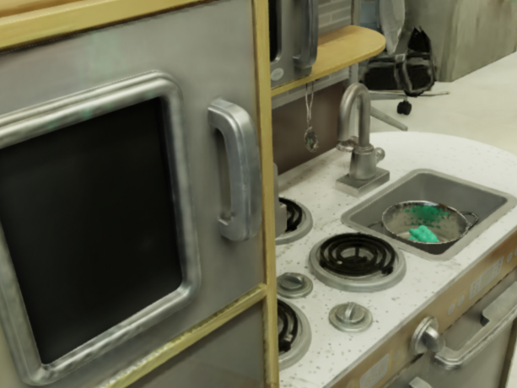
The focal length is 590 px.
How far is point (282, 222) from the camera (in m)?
0.523
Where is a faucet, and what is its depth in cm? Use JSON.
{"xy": [351, 183], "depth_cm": 101.0}
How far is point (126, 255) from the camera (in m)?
0.396
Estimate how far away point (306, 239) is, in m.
0.899
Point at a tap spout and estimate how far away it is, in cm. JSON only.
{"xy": [352, 90], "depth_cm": 90.8}
